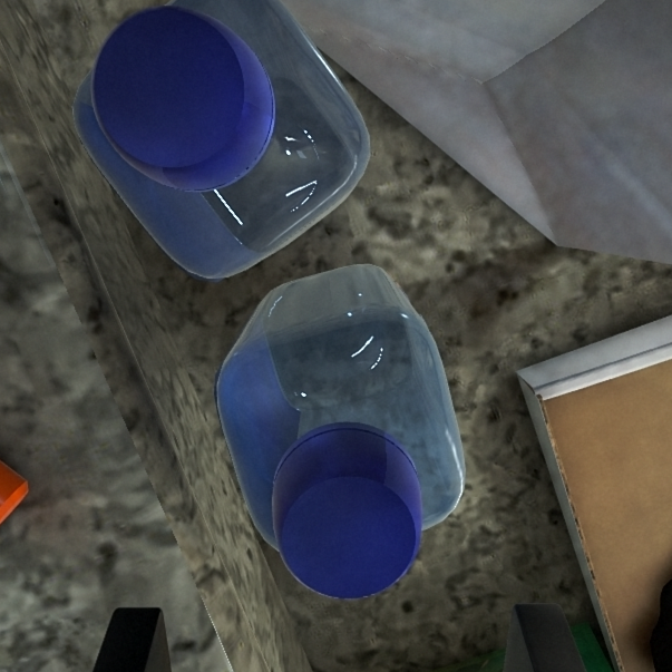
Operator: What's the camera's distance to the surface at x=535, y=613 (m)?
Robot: 0.102 m
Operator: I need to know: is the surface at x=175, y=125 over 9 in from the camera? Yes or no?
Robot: No
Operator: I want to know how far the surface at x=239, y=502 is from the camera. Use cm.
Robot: 31.2 cm
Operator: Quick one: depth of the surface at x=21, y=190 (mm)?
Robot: 182 mm
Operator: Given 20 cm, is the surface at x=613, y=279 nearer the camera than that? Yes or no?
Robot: No
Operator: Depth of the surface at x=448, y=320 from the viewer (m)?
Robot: 0.304 m
